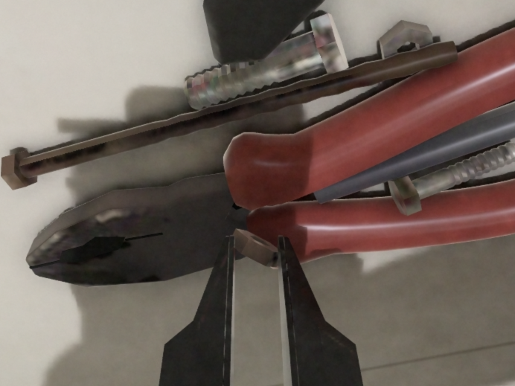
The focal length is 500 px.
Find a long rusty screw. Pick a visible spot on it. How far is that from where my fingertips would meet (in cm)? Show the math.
Where the fingertips would meet: pixel (256, 237), depth: about 12.7 cm
Long rusty screw: pixel (85, 152), depth: about 12.6 cm
Ahead = object depth - fingertip depth = 12.6 - 12.7 = -0.1 cm
Right of the fingertips: about -4.3 cm
Down from the fingertips: about -2.2 cm
Distance = sqrt(ahead^2 + right^2 + down^2) = sqrt((-0.1)^2 + (-4.3)^2 + (-2.2)^2) = 4.8 cm
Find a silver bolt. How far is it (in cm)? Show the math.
Pixel: (274, 66)
Opposite edges: (183, 92), (340, 39)
Size in the image = sqrt((340 - 183)^2 + (92 - 39)^2) = 166 px
Physical size: about 3.7 cm
Distance from the camera = focal length * physical size / size in the image = 500 * 3.7 / 166 = 11.1 cm
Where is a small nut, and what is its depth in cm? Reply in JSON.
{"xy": [251, 241], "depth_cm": 12.1}
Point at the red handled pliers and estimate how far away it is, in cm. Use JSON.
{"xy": [268, 174], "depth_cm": 12.3}
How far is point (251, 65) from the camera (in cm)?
11.1
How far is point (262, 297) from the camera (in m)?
0.176
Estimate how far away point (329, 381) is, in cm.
8.8
